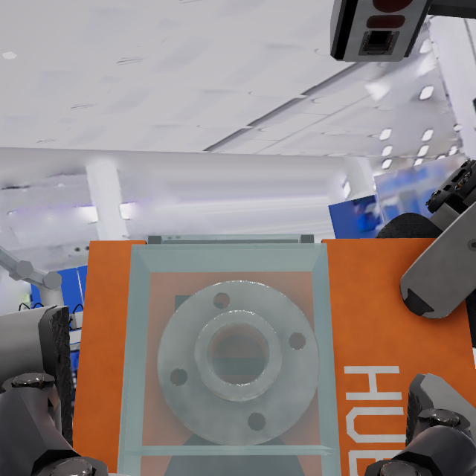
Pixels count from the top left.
Question: How far do the fingertips need to slide left or right to match up with point (468, 210)?
Answer: Right 8.0 cm.

Question: In the wrist camera image, what side-to-side and up-down translation aligns the tool tip with point (427, 288)?
Answer: Right 6.8 cm, up 1.8 cm.

Question: Depth to point (126, 303), please.
Answer: 19.8 cm.

Question: Sideways adjustment for point (126, 303)?
Answer: Left 4.2 cm.

Question: How far does the TCP still need to travel forward to reach the level of point (468, 210)?
Answer: 4.0 cm.

Question: how far away is point (427, 288) from the camera in this shot
Answer: 19.2 cm.

